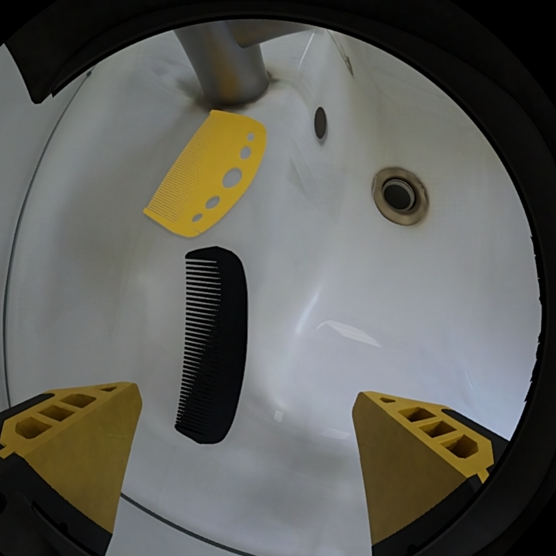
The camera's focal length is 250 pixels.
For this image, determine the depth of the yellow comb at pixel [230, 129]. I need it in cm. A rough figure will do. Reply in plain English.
Depth: 14 centimeters.
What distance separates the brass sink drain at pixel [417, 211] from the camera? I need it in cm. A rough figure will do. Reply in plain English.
Close to 24 centimeters.
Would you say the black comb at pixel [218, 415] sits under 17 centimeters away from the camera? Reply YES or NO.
YES
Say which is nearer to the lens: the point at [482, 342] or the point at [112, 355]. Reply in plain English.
The point at [112, 355] is closest.
